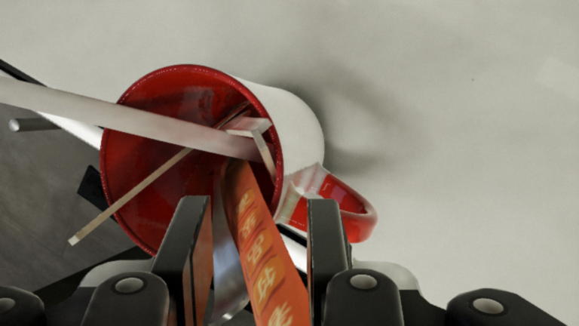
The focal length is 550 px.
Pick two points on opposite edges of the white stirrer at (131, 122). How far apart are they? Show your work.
Physical size ~ 1.2 cm
Edges: (129, 133), (134, 108)
Size in pixels = sqrt((134 - 129)**2 + (133 - 108)**2) = 25 px
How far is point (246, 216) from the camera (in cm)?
24.3
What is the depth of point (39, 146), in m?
1.460
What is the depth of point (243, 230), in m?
0.236
